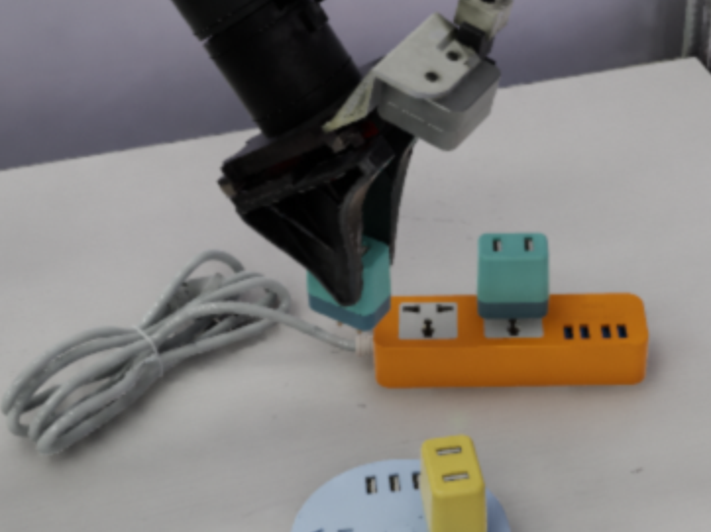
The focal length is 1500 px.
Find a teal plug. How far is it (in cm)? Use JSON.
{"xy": [513, 262], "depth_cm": 85.1}
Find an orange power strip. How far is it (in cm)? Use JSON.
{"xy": [580, 334], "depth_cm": 86.7}
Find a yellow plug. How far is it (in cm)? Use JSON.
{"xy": [452, 527], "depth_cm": 71.4}
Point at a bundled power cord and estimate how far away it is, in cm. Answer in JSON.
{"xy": [128, 366], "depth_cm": 86.7}
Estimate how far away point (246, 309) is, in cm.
87.3
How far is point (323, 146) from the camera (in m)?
0.722
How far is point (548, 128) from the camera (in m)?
1.113
